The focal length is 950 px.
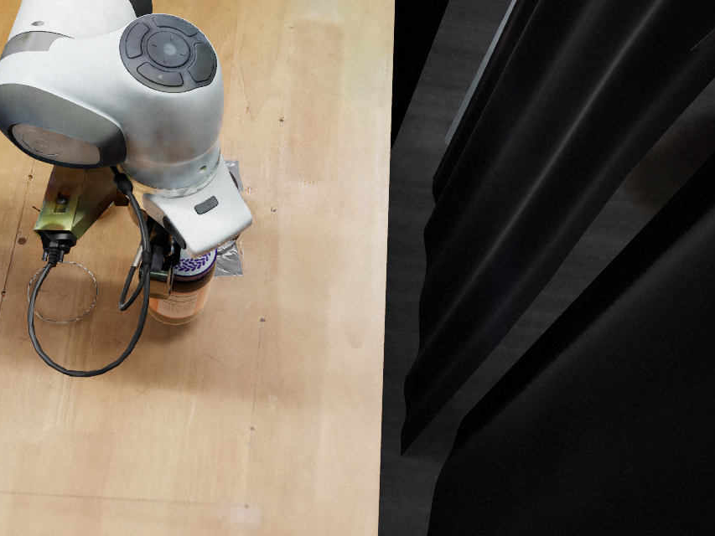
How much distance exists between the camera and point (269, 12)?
1.345 m

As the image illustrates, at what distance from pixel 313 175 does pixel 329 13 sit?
0.902ft

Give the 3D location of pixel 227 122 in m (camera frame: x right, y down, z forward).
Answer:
(-0.172, -0.193, 1.252)

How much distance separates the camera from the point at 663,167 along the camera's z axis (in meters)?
2.453

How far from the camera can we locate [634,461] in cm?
100.9

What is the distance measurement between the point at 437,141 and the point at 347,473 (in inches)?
55.70

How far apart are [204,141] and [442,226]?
54.01 inches

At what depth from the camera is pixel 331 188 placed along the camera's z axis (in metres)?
1.236

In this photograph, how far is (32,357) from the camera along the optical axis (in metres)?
1.066

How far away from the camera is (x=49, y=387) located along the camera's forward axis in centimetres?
105.5

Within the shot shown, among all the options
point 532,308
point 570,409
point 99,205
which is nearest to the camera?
point 99,205

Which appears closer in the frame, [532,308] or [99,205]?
[99,205]

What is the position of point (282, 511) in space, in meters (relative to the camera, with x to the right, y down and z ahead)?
(-0.083, 0.268, 1.042)

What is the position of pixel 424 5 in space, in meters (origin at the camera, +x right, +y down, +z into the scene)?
(0.130, -0.512, 1.851)

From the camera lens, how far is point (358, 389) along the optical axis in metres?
1.121

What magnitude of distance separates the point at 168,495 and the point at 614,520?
48.1cm

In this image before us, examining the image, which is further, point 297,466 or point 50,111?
point 297,466

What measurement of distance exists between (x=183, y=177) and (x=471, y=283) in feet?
3.017

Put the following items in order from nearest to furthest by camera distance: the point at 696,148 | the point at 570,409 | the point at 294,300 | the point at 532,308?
the point at 294,300 < the point at 570,409 < the point at 532,308 < the point at 696,148

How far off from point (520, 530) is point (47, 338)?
0.690 m

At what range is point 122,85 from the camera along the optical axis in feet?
2.225

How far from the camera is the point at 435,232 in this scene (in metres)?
2.134

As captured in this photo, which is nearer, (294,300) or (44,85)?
(44,85)
